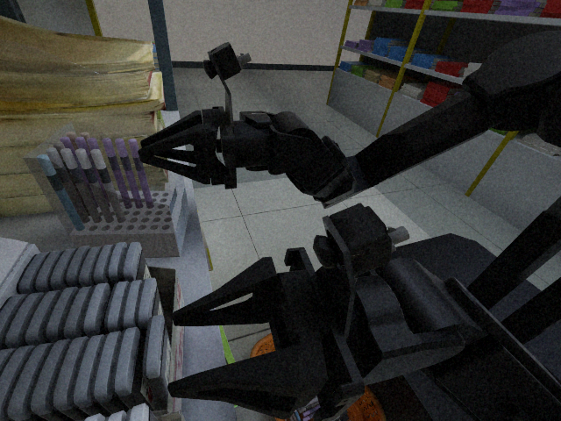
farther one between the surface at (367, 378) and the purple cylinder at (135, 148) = purple cylinder at (135, 148)
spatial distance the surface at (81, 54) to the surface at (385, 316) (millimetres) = 479
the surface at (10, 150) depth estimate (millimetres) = 303
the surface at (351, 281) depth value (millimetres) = 133
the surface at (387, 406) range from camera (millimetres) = 656
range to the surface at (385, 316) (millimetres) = 167
